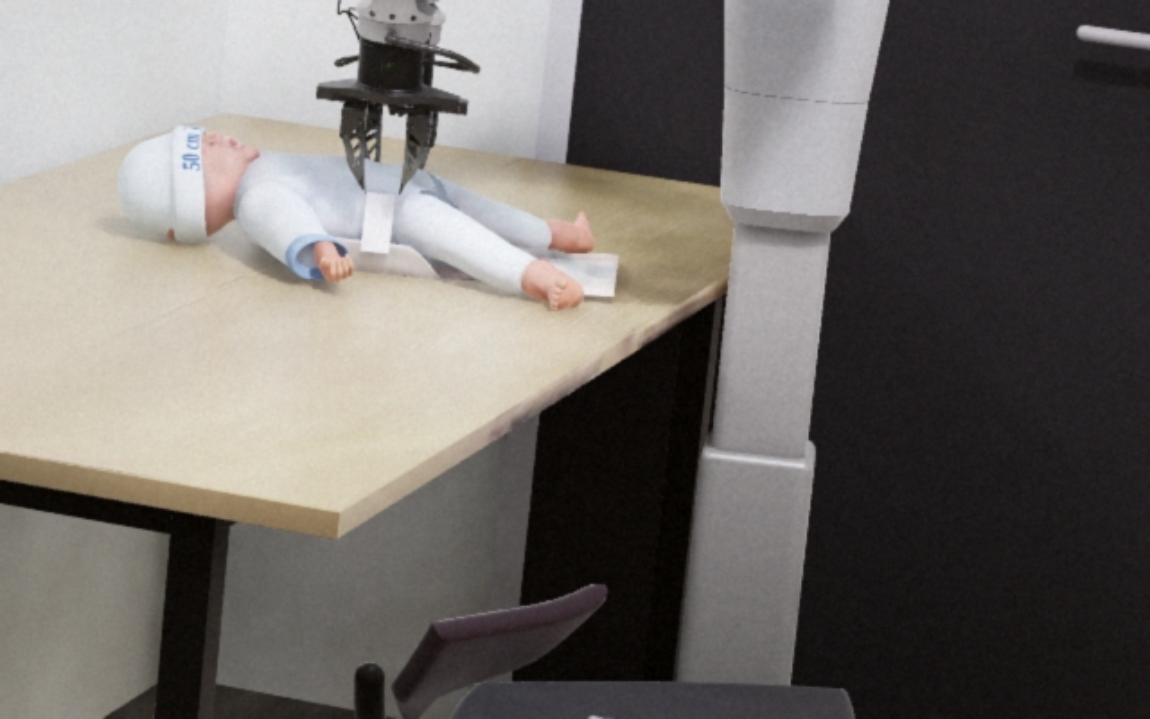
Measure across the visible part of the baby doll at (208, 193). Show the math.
Physical size ≈ 27.0 cm
Opposite edges: (118, 175), (362, 225)
Apparent size = √((362 - 118)² + (225 - 175)²) = 249 px
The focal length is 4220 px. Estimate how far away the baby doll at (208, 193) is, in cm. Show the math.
Distance = focal length · physical size / apparent size = 4220 · 27.0 / 249 = 457.6 cm
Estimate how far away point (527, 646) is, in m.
3.678
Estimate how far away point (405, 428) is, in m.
3.792
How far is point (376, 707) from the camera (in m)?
3.674
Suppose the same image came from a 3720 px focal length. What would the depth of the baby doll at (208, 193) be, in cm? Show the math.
Distance = focal length · physical size / apparent size = 3720 · 27.0 / 249 = 403.4 cm
